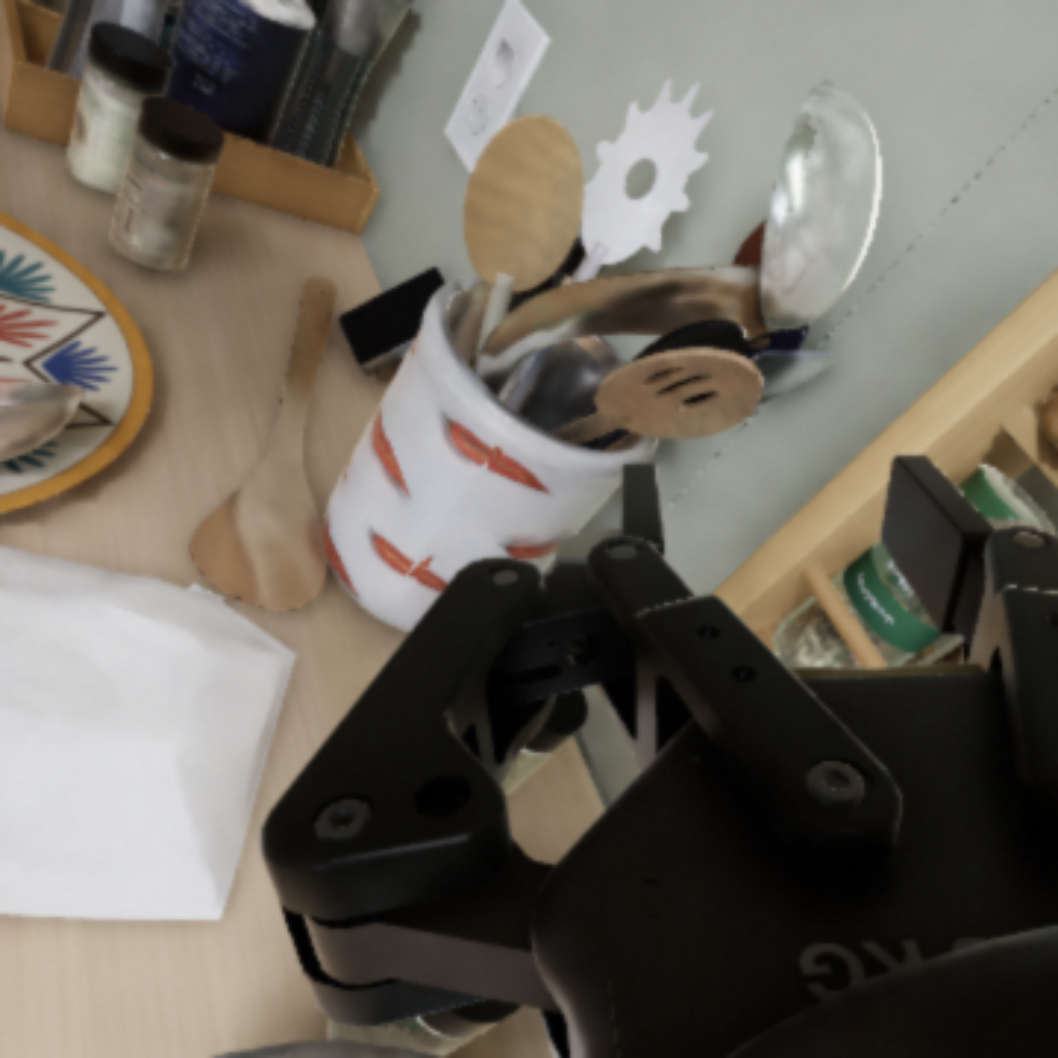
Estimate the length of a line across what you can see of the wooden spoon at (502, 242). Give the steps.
Real size ≈ 5.2 cm
Edges: (464, 242), (573, 242)
Apparent size = 573 − 464 = 109 px
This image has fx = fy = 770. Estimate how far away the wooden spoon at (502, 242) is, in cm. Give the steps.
Distance from the camera = focal length × real size / apparent size = 770 × 5.2 / 109 = 36.7 cm
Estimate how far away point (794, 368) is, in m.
0.364
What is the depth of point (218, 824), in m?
0.326
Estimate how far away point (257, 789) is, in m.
0.357
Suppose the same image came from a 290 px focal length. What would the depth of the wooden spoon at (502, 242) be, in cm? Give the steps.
Distance from the camera = focal length × real size / apparent size = 290 × 5.2 / 109 = 13.8 cm
